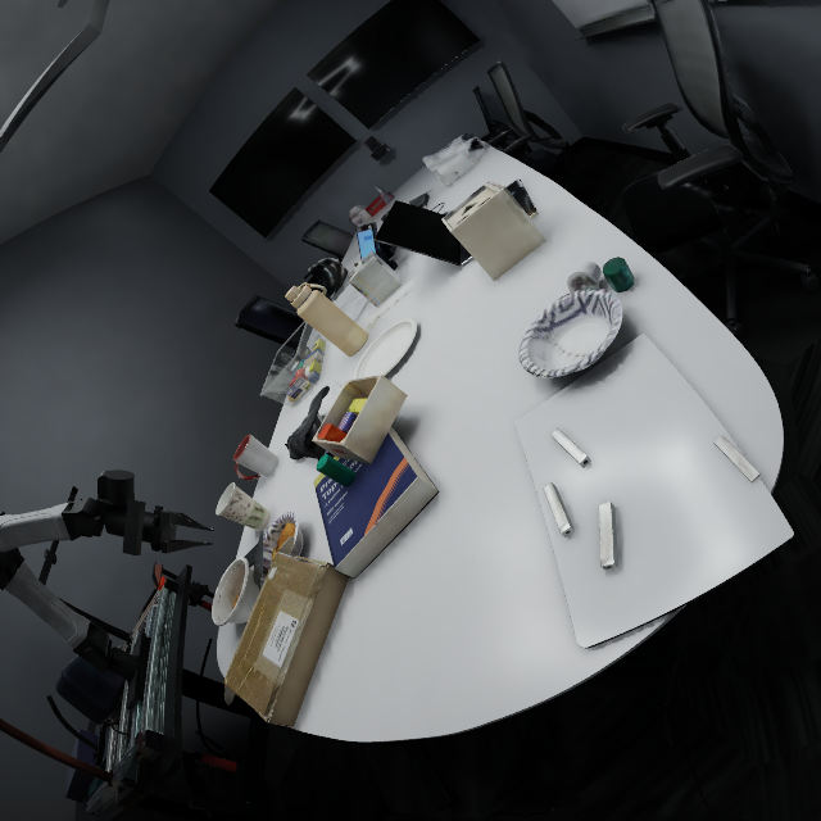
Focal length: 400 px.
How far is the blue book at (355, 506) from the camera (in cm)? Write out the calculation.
Real size: about 18.6 cm
Endpoints: (326, 536), (410, 452)
Apparent size = sqrt((410 - 326)^2 + (536 - 452)^2) = 119 px
Distance from the camera = focal length * real size / apparent size = 400 * 18.6 / 119 = 62.5 cm
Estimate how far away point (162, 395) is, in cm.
210.3
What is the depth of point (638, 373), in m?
0.40
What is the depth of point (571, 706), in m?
0.81
